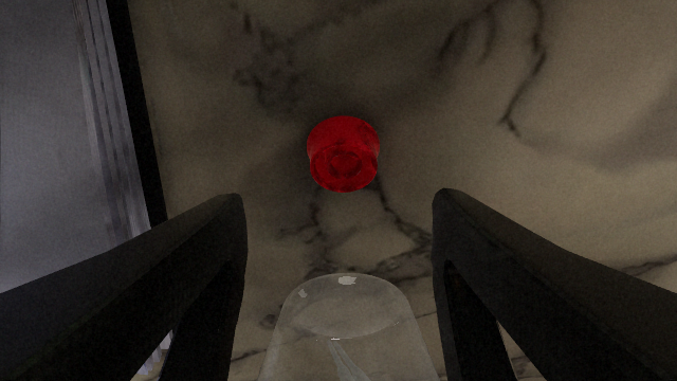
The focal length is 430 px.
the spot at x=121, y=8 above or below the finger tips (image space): Above.
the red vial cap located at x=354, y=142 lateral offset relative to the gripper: Right by 4mm.
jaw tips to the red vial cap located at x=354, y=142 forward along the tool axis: 14mm.
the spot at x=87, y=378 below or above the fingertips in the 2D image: Below.
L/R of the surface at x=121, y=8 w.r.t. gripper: Left.
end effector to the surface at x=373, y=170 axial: 15mm.
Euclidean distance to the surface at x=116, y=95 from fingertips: 54mm.
